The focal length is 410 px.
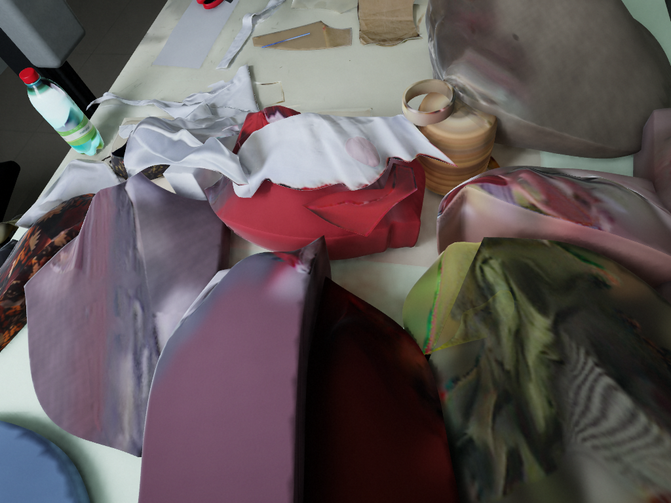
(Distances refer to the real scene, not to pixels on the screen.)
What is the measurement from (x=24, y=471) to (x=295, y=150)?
60.3 centimetres

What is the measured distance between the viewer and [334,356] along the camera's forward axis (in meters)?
0.502

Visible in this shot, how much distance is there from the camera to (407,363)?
19.23 inches

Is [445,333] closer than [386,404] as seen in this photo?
No

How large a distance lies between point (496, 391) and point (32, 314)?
2.361 feet

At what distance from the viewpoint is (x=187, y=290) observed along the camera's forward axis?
25.86 inches

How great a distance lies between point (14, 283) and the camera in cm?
70.3

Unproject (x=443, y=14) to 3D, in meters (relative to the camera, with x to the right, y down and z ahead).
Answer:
(0.196, -0.430, 0.748)

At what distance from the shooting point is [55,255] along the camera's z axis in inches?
28.39

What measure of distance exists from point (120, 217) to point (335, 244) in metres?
0.354

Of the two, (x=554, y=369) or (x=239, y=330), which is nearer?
(x=554, y=369)

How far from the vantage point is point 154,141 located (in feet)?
2.374

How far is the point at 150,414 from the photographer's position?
0.525 metres

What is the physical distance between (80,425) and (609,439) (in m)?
0.680

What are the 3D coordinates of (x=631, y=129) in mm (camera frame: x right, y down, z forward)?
(519, -214, 722)

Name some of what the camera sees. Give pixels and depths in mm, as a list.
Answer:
- yellow-green cloth (426, 309): 528 mm
- dark red cloth (356, 379): 480 mm
- crumpled white cloth (191, 145): 719 mm
- wide light grey strip (189, 48): 1118 mm

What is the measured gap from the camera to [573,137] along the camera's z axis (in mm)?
666

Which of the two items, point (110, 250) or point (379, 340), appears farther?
point (110, 250)
